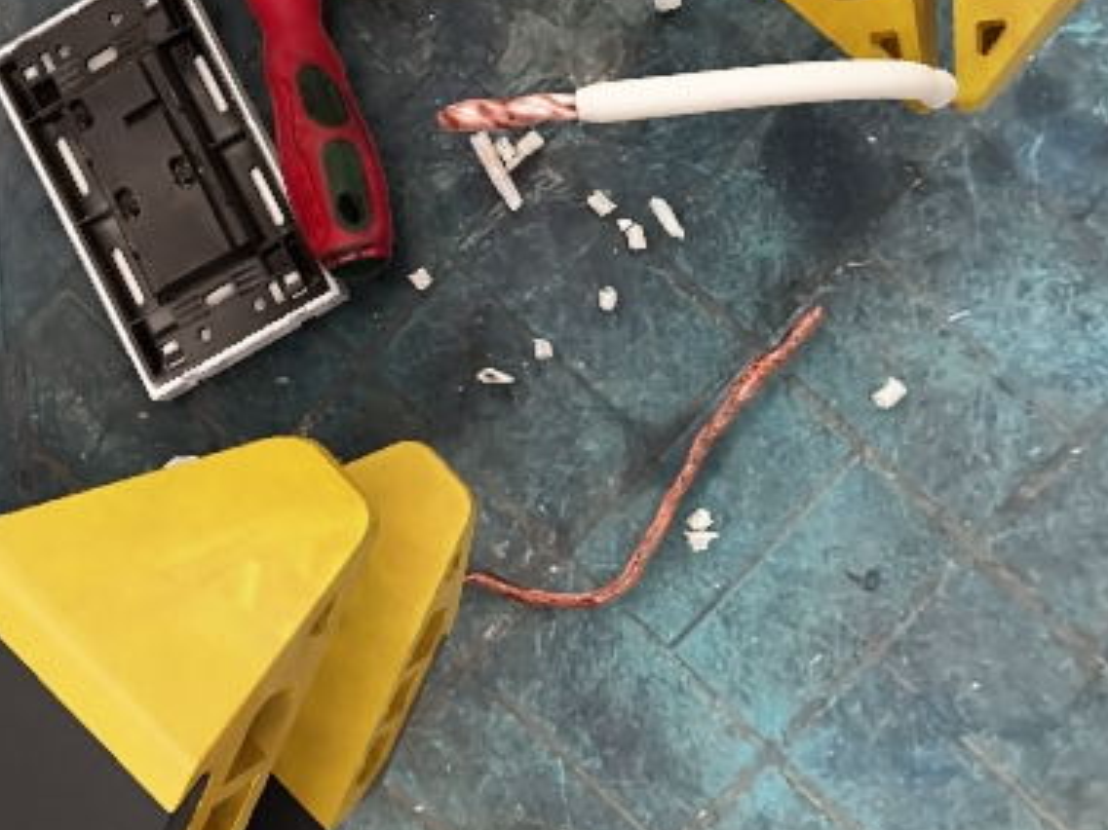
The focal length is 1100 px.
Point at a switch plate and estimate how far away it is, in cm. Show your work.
Pixel: (133, 51)
Edge pixels: (76, 3), (253, 353)
Apparent span = sqrt((253 - 76)^2 + (353 - 3)^2) = 392 px
Real span ≈ 12.4 cm
Distance from the camera = focal length * real span / apparent span = 1100 * 12.4 / 392 = 34.8 cm
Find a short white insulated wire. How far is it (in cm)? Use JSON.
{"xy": [688, 94], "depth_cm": 15.9}
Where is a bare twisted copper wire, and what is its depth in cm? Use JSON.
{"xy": [630, 577], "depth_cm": 34.2}
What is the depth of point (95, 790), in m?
0.11
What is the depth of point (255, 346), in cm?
35.2
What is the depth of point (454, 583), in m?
0.18
